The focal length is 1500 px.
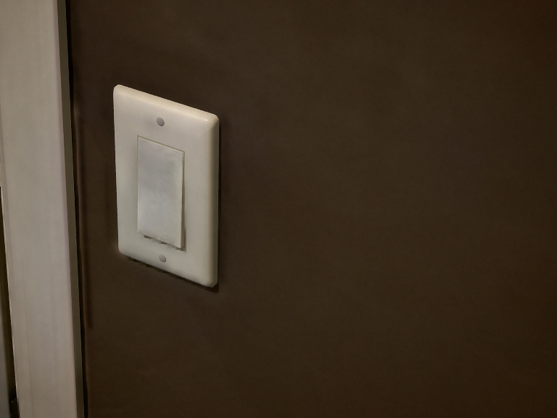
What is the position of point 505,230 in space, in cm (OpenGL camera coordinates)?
(11.9, -1.1, -78.4)

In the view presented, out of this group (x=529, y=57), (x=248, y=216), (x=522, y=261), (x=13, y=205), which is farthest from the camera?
(x=13, y=205)

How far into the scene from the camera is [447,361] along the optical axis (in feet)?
2.783

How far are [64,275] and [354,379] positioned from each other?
20.4cm

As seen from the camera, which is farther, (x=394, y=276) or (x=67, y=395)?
(x=67, y=395)

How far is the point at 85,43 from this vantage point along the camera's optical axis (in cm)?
86.7

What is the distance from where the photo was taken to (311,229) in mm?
850

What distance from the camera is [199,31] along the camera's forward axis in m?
0.820

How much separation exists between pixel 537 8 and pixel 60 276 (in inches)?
15.32

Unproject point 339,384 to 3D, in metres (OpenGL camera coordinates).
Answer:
(0.037, -0.105, -0.899)

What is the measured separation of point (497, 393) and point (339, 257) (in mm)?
117

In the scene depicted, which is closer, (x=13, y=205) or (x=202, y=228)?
(x=202, y=228)

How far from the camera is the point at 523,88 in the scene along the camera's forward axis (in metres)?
0.738

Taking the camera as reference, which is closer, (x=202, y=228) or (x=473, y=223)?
(x=473, y=223)

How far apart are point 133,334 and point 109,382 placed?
0.054 meters

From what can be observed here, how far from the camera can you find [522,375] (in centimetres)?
82.6

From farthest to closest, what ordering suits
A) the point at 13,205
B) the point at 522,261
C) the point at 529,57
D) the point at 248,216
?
1. the point at 13,205
2. the point at 248,216
3. the point at 522,261
4. the point at 529,57

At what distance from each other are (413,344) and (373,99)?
0.154 metres

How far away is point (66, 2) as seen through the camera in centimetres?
85.8

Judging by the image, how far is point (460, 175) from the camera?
0.781m

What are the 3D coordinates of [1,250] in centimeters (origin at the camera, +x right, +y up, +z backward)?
(-18.6, -2.8, -100.6)

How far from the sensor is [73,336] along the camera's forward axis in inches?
38.85
